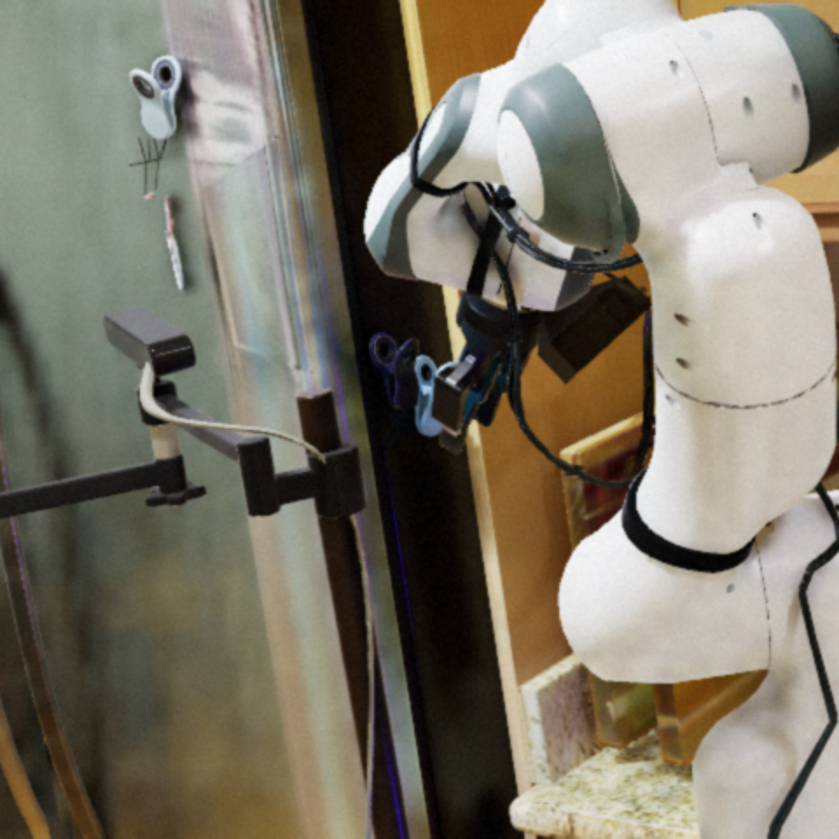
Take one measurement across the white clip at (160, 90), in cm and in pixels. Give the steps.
Actual size ~ 6.3 cm
Edge pixels: (153, 64), (172, 134)
Size in the image = sqrt((172 - 153)**2 + (134 - 64)**2) = 73 px
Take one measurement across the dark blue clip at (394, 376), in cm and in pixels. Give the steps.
Actual size ~ 6.1 cm
Edge pixels: (394, 339), (394, 407)
Size in the image = 407 - 339 = 68 px
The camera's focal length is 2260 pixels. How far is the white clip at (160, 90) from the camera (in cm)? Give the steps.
Distance from the camera = focal length * actual size / size in the image = 2260 * 6.3 / 73 = 195.0 cm
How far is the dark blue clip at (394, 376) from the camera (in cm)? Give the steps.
Distance from the camera = focal length * actual size / size in the image = 2260 * 6.1 / 68 = 202.7 cm
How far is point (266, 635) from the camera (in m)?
2.097
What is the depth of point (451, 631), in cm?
211.9
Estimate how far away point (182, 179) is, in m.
2.000
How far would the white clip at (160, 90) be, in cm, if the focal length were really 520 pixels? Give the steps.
Distance from the camera = focal length * actual size / size in the image = 520 * 6.3 / 73 = 44.9 cm
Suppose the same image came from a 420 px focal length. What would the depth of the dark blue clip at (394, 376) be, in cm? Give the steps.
Distance from the camera = focal length * actual size / size in the image = 420 * 6.1 / 68 = 37.7 cm
